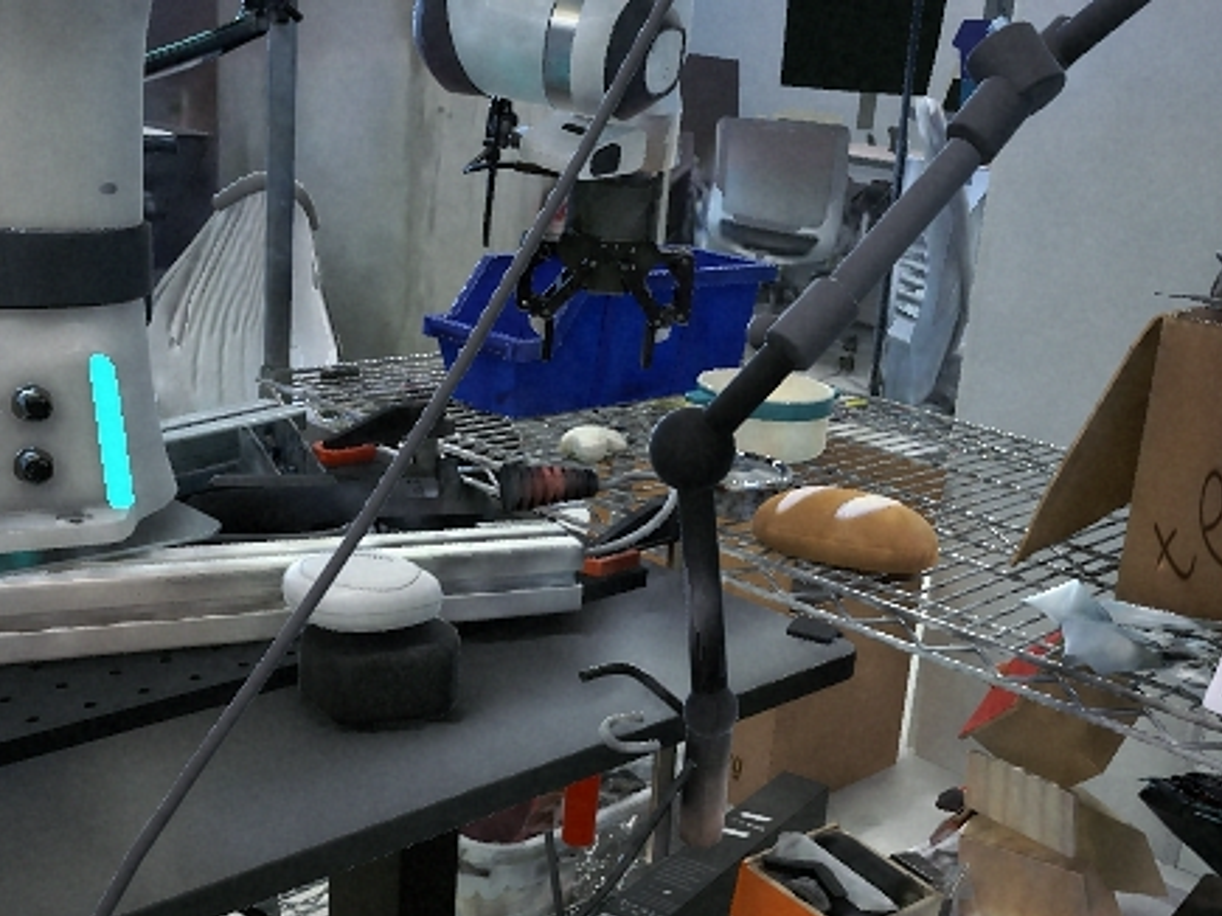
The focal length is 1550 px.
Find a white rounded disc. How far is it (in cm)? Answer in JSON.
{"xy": [383, 616], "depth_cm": 70.8}
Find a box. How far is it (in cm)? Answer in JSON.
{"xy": [1060, 886], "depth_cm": 140.9}
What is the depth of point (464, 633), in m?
0.835
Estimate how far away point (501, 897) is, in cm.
161.6
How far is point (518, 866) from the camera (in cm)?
160.7
